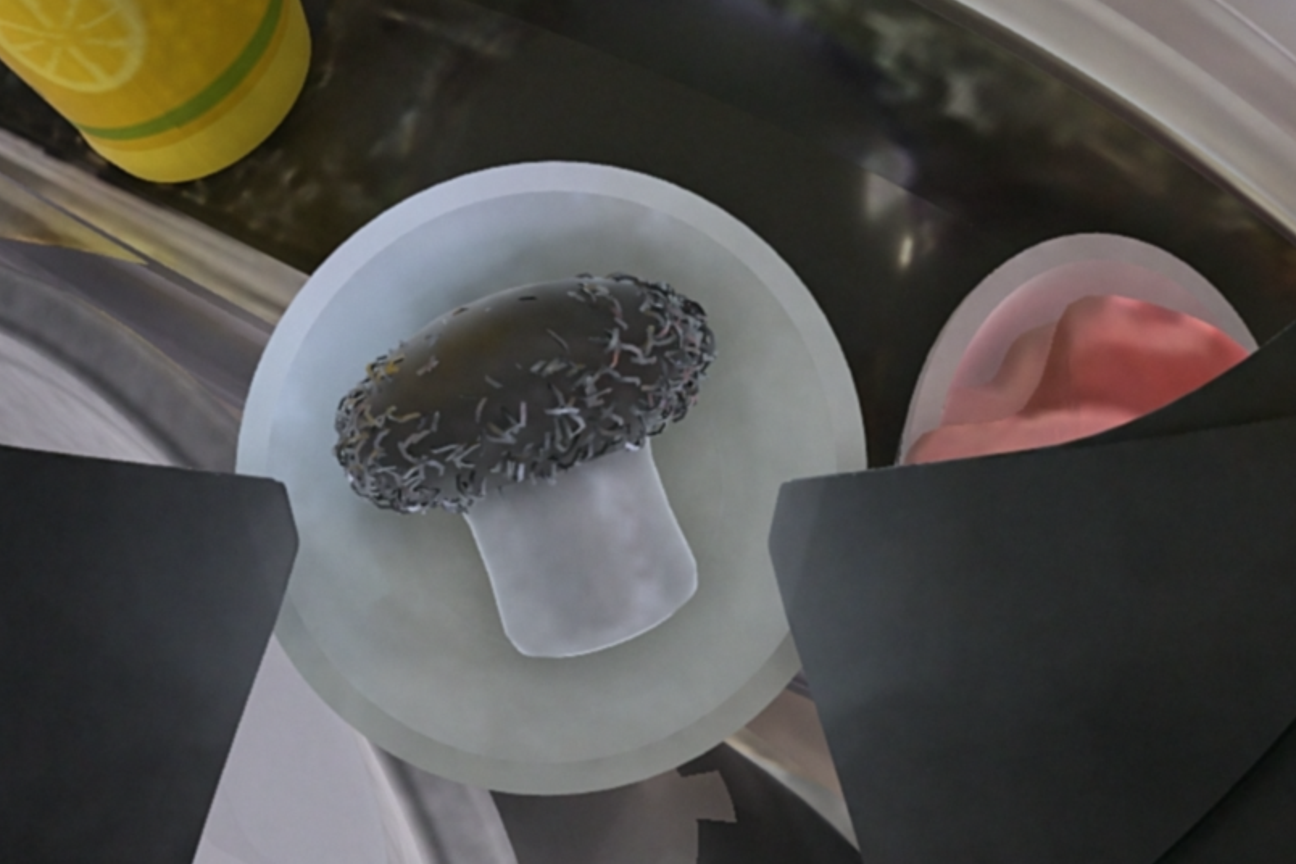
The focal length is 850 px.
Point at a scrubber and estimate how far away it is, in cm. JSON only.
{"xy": [577, 355], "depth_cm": 11.0}
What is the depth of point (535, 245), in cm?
14.5
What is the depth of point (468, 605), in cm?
15.0
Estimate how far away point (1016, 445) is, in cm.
11.0
